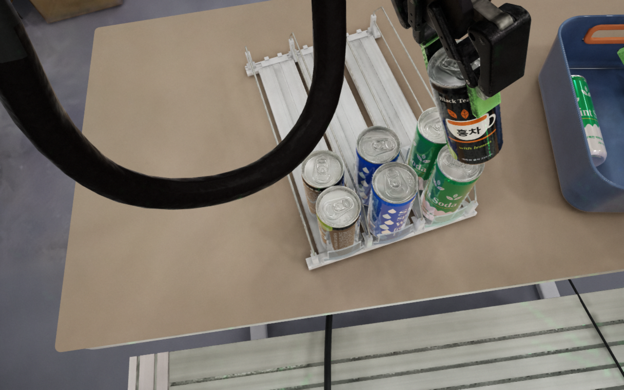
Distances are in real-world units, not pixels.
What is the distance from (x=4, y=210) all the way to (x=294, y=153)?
186.5 centimetres

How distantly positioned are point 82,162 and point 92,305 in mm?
452

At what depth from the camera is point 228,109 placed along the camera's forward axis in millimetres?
698

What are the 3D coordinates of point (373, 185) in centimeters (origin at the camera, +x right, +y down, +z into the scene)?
(6.9, -1.1, 45.9)

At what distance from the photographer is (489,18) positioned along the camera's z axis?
0.789ft

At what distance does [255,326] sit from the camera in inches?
54.02

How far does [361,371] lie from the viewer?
640 mm

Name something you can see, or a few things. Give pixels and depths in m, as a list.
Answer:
- black cable (329, 347): 0.618 m
- blue beverage can (394, 180): 0.465 m

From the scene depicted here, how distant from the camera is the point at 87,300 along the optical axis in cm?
57.7

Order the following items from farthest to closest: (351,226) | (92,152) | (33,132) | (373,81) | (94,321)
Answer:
1. (373,81)
2. (94,321)
3. (351,226)
4. (92,152)
5. (33,132)

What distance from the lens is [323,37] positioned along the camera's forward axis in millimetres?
256

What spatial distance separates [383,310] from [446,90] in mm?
1174

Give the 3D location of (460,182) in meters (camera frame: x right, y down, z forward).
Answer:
(0.167, -0.014, 0.458)

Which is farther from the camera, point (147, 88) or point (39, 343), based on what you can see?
point (39, 343)

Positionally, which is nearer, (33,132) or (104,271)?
(33,132)

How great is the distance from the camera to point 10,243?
5.266 ft

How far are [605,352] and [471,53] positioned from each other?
58.2cm

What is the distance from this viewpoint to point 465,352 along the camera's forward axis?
64.0 cm
